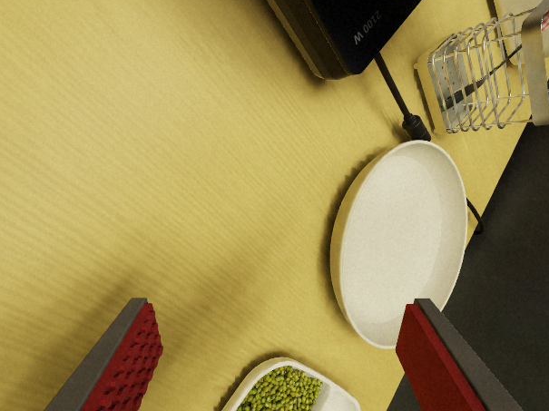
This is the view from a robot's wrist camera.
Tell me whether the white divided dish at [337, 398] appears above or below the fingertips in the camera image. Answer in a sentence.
In the camera image, the white divided dish at [337, 398] is below the fingertips.
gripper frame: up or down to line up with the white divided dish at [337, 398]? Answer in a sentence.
In gripper coordinates, the vertical direction toward the white divided dish at [337, 398] is down.
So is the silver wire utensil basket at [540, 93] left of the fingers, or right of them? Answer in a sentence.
In this image, the silver wire utensil basket sits on the gripper's right.
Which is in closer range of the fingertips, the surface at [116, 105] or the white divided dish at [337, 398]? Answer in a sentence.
Of the surface at [116, 105] and the white divided dish, the fingers are closer to the surface at [116, 105].
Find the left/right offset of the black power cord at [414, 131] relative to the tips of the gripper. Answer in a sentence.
With respect to the gripper tips, the lateral displacement of the black power cord at [414, 131] is 0.135 meters right.
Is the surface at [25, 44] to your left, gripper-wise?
yes
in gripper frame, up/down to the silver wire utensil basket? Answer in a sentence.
The TCP, moving up or down in the tool frame to center on the silver wire utensil basket, needs to go 0.066 meters up.
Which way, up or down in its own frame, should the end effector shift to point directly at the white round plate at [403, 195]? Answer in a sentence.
In gripper coordinates, pointing straight at the white round plate at [403, 195] requires the gripper to move down.
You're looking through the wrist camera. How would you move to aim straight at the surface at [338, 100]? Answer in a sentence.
Before approaching the surface at [338, 100], the arm must first move 0.056 meters right and 0.060 meters up.
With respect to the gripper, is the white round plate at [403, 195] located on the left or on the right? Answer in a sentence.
Measured against the claw, the white round plate lies right.
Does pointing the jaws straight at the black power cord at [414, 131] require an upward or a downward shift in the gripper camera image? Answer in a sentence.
For the fingers to point right at the black power cord at [414, 131], the wrist-cam view says move up.
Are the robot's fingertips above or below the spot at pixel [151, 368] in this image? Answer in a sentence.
The robot's fingertips appear above the spot at pixel [151, 368] in the image.
